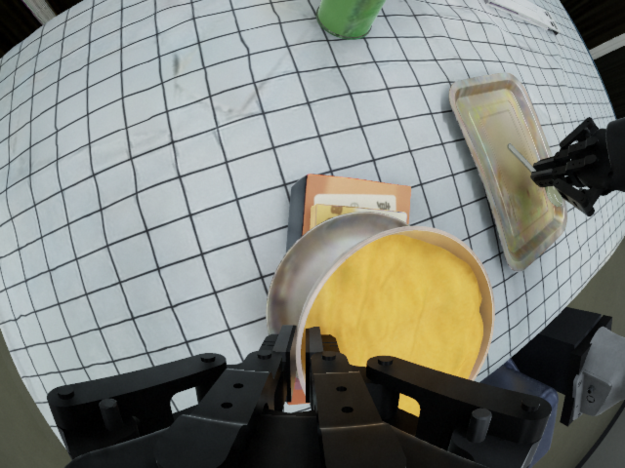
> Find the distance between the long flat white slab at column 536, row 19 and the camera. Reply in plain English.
In this image, the depth of the long flat white slab at column 536, row 19 is roughly 33.7 cm.
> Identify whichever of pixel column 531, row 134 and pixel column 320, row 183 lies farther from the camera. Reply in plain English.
Of pixel column 531, row 134 and pixel column 320, row 183, the more distant from the viewpoint is pixel column 531, row 134.
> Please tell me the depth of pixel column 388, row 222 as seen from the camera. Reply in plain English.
Judging by eye, pixel column 388, row 222 is 20.0 cm from the camera.
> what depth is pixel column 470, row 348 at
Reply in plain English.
The depth of pixel column 470, row 348 is 13.9 cm.
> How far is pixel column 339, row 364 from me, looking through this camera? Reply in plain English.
Measured from the camera, pixel column 339, row 364 is 8.4 cm away.
